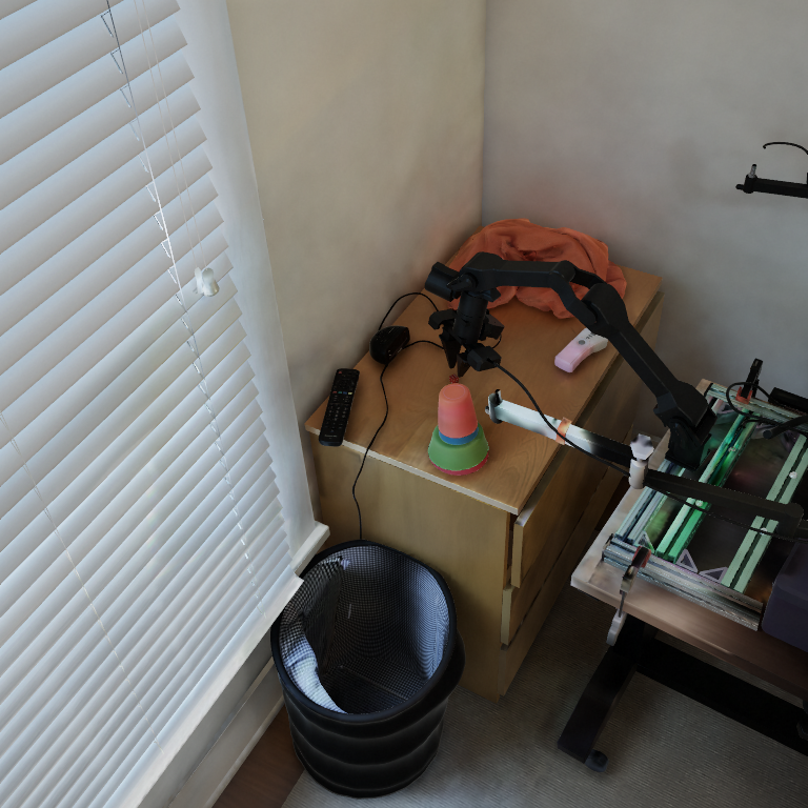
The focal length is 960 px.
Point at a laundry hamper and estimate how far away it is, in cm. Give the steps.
Position in the image: (347, 652)
Endpoints: (342, 542), (401, 789)
Span in pixels = sqrt((401 - 342)**2 + (789 - 542)**2) = 254 px
Physical span ~ 57.6 cm
Depth = focal length * physical span / span in pixels = 960 * 57.6 / 254 = 217.7 cm
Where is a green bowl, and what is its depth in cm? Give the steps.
Position in the image: (475, 450)
Endpoints: (428, 449), (488, 444)
Span in pixels = sqrt((488 - 428)**2 + (449 - 444)**2) = 60 px
Physical span ~ 11.7 cm
Depth = focal length * physical span / span in pixels = 960 * 11.7 / 60 = 187.2 cm
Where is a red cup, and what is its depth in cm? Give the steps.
Position in the image: (465, 423)
Endpoints: (457, 382), (457, 438)
Span in pixels = 438 - 382 = 56 px
Physical span ~ 10.6 cm
Depth = focal length * physical span / span in pixels = 960 * 10.6 / 56 = 181.7 cm
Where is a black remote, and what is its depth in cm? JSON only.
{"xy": [336, 437], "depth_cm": 191.4}
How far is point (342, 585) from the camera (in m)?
2.191
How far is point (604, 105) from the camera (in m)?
2.145
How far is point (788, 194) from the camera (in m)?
1.887
